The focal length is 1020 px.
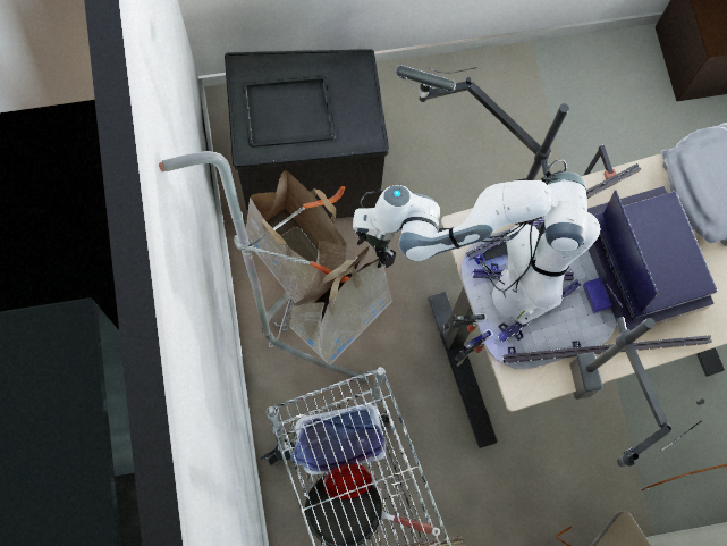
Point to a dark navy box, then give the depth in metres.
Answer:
(662, 234), 3.285 metres

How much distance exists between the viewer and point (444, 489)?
418.1 cm

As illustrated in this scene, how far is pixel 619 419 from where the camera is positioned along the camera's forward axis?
168.80 inches

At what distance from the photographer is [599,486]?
420.4 centimetres

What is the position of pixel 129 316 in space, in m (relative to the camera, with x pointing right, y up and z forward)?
(-0.423, -0.078, 1.850)

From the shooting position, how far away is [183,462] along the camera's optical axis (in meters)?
1.930

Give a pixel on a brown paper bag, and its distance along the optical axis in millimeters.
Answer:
(327, 320), 3027 millimeters

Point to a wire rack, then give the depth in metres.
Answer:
(282, 446), 3.910 metres

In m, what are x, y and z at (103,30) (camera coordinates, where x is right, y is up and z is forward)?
(-0.514, 0.480, 2.017)

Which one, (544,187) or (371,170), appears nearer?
(544,187)

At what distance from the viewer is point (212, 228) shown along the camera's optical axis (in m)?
3.935

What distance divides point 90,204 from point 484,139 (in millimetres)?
1792

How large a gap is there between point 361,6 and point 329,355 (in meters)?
1.749

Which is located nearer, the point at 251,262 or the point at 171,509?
the point at 171,509

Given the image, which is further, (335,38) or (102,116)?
(335,38)

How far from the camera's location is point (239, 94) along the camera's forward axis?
3.906m

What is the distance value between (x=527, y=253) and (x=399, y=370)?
1.492m

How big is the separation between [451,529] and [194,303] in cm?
192.1

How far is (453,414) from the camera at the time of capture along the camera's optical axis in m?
4.273

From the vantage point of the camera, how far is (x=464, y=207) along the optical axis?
454.6 centimetres
